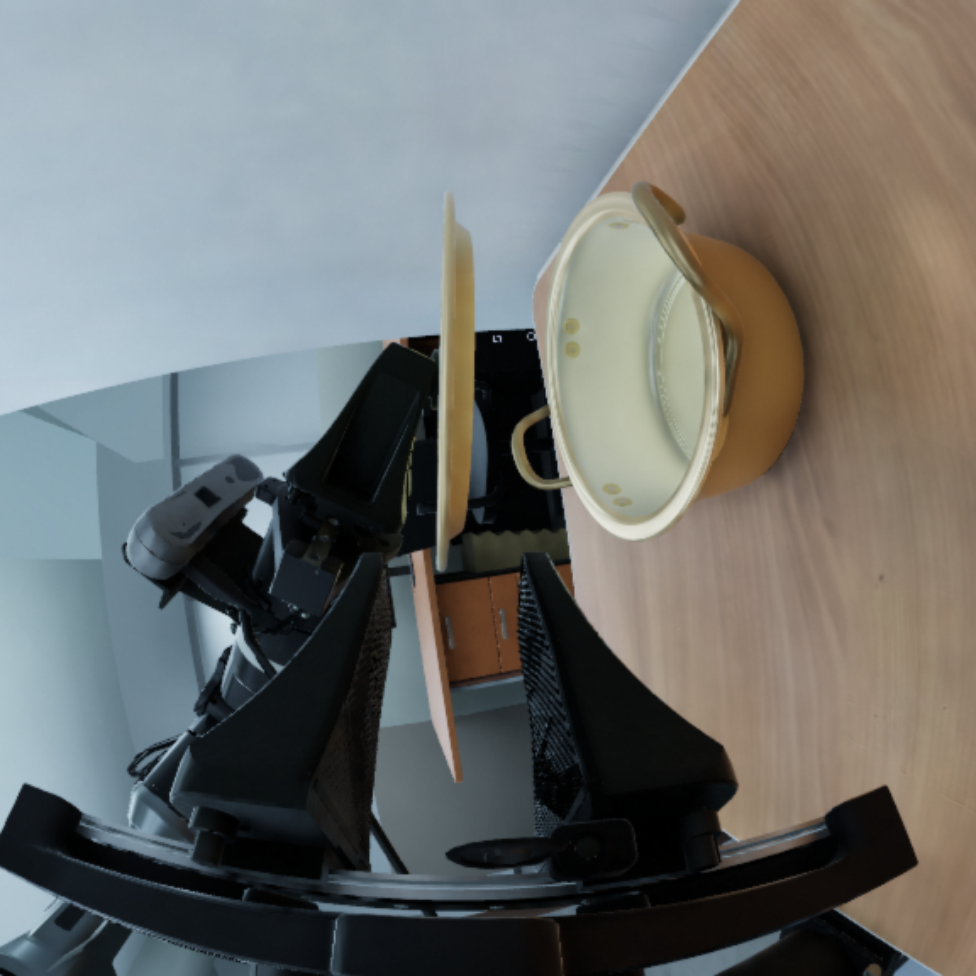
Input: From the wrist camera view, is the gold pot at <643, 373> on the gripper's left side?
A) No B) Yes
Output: A
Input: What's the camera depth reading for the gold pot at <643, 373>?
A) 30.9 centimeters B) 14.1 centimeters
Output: A
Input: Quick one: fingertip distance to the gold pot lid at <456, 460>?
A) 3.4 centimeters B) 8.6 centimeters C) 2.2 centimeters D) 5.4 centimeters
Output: D
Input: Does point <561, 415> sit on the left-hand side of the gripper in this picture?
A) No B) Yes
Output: A
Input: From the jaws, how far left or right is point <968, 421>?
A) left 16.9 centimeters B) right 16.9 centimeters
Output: B
